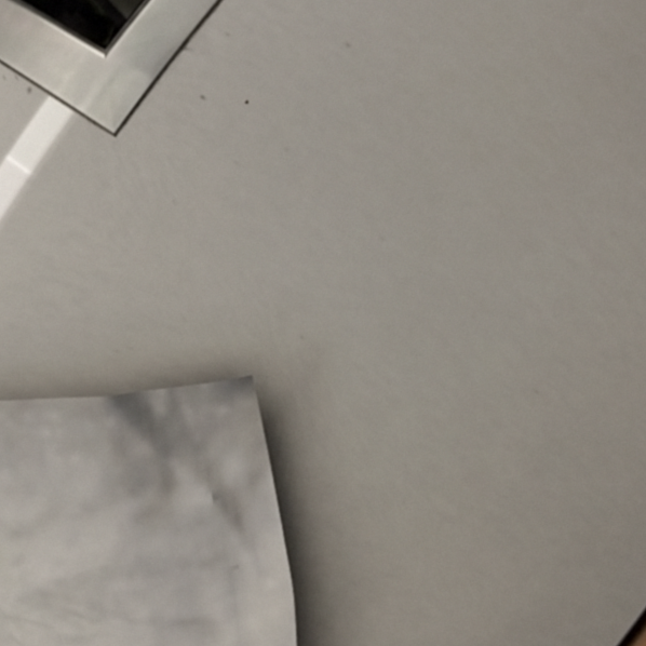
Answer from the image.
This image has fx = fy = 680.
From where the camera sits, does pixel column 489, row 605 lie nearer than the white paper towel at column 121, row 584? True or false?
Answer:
false
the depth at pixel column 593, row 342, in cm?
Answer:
17.8cm
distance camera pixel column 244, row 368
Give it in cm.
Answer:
17.3cm
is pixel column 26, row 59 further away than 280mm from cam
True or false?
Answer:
false
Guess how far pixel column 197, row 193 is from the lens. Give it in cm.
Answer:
17.2cm
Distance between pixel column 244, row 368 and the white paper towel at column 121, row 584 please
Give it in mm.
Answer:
63mm
